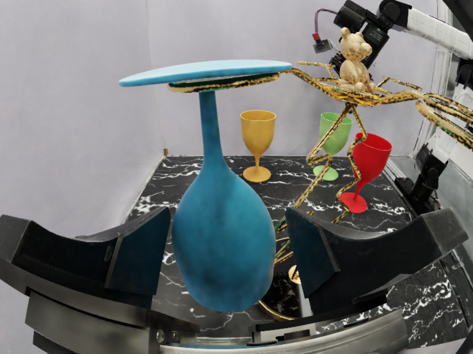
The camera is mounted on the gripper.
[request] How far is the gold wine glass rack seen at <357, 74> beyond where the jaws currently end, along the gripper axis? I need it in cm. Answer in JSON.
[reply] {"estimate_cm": 4.1}
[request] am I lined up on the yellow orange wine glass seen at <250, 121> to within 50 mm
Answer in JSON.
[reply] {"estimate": false}
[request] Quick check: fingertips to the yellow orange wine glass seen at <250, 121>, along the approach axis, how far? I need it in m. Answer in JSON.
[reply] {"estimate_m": 0.298}
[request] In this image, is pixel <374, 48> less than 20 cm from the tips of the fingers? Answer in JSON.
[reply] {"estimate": false}
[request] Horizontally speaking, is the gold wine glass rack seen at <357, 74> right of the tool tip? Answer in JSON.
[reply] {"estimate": true}
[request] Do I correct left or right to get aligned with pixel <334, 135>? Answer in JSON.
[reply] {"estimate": "right"}
